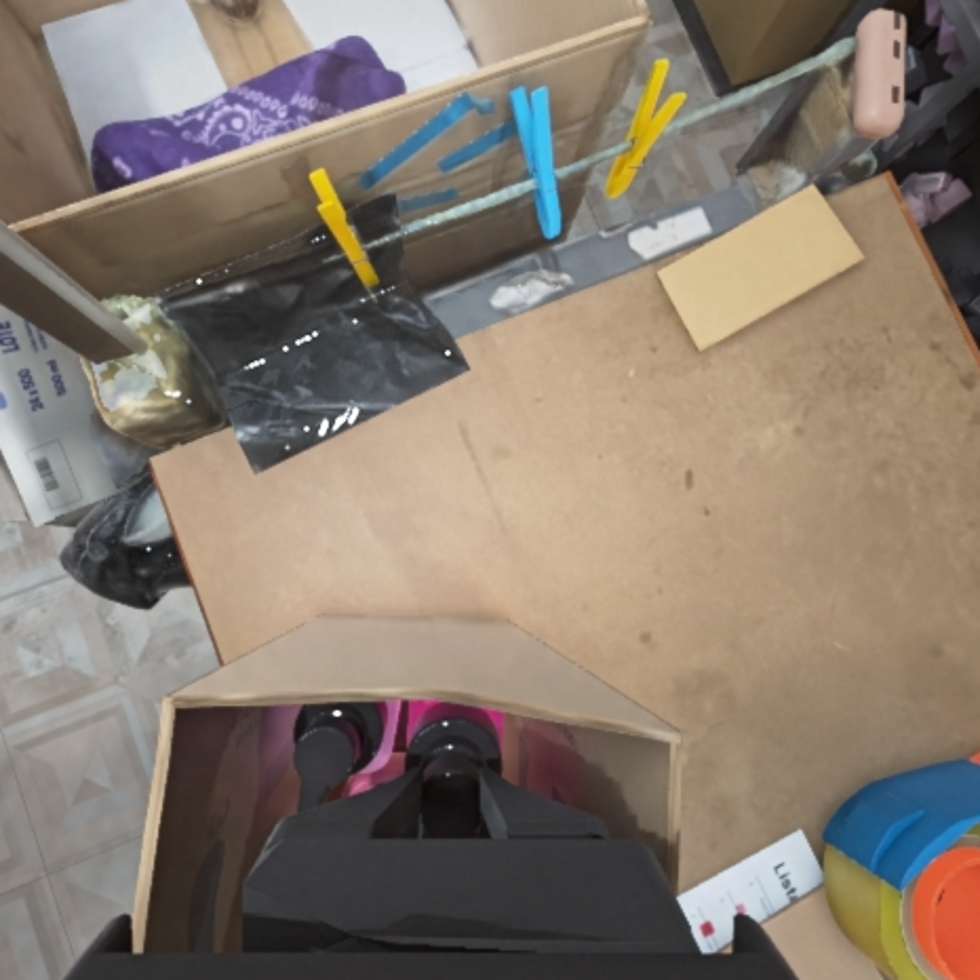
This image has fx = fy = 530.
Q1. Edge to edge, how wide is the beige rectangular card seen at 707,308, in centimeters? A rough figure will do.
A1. 7cm

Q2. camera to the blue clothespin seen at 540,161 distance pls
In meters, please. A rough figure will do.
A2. 0.34m

